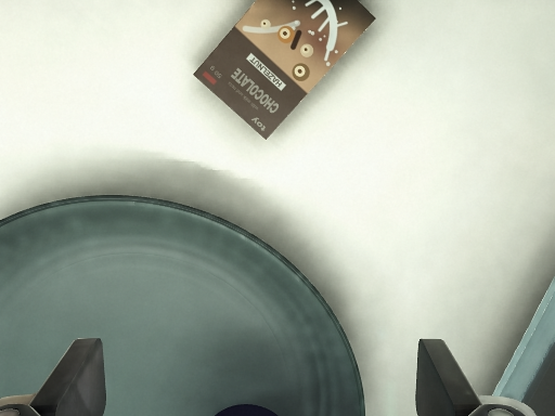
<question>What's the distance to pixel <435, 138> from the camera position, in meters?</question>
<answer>approx. 0.336 meters</answer>
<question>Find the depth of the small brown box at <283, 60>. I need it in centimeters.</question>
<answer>approx. 30.9 centimeters</answer>
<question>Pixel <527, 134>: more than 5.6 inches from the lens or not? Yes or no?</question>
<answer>yes</answer>
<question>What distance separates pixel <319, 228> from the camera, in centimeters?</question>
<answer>approx. 35.0 centimeters</answer>
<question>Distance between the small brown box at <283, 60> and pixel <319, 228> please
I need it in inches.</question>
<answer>approx. 3.7 inches</answer>
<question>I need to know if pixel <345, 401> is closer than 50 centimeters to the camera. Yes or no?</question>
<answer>yes</answer>
